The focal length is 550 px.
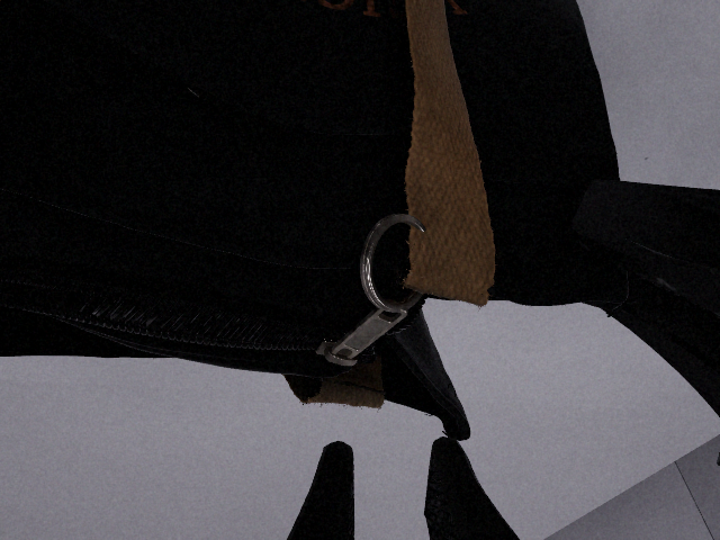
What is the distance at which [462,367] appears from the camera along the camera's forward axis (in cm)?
53.8

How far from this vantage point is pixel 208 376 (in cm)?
50.0

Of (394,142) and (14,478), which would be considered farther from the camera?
(14,478)

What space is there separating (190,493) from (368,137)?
67.7 cm

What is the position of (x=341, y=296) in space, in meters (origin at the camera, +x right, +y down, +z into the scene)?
(-0.005, 0.007, 0.141)

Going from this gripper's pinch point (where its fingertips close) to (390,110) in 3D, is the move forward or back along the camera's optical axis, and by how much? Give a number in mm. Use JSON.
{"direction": "forward", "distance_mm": 27}

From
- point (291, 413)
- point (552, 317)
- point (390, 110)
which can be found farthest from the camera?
point (291, 413)

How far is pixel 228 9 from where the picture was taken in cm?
13.1

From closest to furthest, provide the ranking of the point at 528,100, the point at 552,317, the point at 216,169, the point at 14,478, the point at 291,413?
the point at 216,169
the point at 528,100
the point at 552,317
the point at 291,413
the point at 14,478

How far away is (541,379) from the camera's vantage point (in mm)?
575

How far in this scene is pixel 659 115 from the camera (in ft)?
1.095

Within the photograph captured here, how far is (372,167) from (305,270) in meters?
0.035

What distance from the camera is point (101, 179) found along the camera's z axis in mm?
111

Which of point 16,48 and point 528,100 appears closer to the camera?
point 16,48

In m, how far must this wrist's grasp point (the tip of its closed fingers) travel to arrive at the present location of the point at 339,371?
0.040

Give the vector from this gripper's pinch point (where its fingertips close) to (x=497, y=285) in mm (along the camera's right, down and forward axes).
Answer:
(28, -44, 16)

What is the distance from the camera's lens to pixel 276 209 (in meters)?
0.130

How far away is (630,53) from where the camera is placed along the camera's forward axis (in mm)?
300

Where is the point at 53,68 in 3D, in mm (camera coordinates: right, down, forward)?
(-63, -41, 112)

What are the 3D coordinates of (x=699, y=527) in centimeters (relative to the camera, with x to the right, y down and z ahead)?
(50.8, 38.5, 81.8)

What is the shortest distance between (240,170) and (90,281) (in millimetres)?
42

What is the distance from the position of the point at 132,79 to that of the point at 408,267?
7.6 cm

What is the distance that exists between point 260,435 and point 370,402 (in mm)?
463

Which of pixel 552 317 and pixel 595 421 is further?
pixel 595 421

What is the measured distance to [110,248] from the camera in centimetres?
11.7

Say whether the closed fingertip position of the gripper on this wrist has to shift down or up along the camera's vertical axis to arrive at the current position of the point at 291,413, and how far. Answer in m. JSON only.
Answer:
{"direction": "down", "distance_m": 0.102}

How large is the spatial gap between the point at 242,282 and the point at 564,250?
0.084 metres
